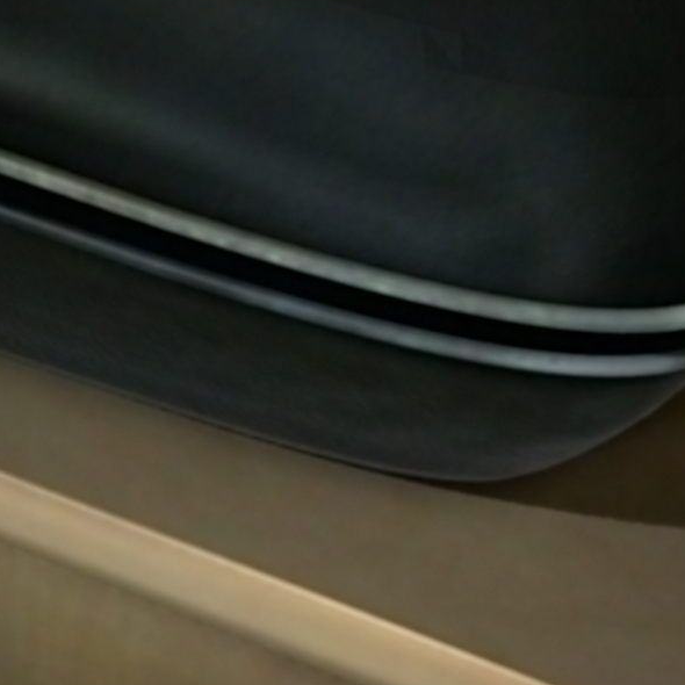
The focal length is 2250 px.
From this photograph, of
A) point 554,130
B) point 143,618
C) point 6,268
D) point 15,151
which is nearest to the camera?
point 554,130

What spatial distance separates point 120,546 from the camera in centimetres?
39.0

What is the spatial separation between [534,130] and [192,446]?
0.109 metres

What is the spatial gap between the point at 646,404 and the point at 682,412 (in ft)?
0.225

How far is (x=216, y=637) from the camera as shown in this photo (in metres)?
0.819

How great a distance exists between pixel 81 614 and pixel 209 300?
1.674 feet

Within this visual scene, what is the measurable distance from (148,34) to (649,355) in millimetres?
88

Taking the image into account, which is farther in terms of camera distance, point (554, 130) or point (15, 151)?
point (15, 151)

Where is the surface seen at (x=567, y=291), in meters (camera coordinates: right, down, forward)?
(0.033, -0.007, 0.326)

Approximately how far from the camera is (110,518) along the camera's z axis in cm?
38.6

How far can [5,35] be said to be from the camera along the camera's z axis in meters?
0.330

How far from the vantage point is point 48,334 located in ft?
1.248

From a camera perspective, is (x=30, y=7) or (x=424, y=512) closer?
(x=30, y=7)

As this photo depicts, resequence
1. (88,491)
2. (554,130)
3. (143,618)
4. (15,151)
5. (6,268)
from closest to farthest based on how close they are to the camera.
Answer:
(554,130), (15,151), (6,268), (88,491), (143,618)

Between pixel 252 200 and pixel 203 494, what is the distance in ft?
0.260

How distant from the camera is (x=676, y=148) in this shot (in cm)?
32.0

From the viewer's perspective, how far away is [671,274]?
0.327m

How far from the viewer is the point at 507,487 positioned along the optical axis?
404 mm

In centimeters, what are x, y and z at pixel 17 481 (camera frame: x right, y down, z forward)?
(-5.6, 2.4, 38.8)

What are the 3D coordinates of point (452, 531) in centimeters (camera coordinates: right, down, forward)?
(1.9, 3.3, 39.5)

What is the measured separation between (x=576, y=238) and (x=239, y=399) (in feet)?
0.259

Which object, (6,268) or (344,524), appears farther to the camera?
(344,524)

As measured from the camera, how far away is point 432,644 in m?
0.378
